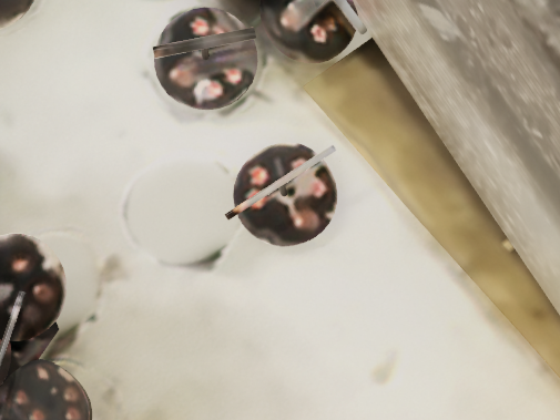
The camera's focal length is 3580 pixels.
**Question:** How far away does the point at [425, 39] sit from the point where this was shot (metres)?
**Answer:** around 0.844 m

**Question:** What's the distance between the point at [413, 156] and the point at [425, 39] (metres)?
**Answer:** around 0.049 m

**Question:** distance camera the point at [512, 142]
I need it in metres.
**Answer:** around 0.829 m

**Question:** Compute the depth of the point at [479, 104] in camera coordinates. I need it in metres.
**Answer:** around 0.835 m

